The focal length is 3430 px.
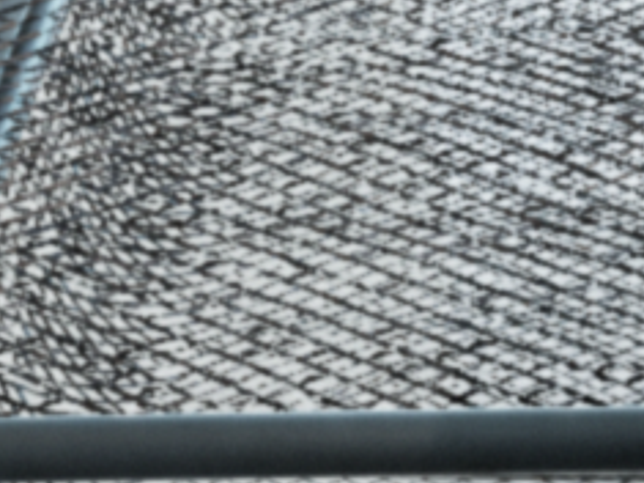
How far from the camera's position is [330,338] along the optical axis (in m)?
0.628

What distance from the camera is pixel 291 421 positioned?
0.995 feet

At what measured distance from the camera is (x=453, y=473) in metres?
0.302

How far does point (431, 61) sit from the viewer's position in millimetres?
356

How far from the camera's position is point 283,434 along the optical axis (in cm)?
30.3

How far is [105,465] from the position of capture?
305 millimetres

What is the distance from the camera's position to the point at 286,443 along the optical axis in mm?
302

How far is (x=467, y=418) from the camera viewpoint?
0.301m

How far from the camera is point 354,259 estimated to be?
327 mm
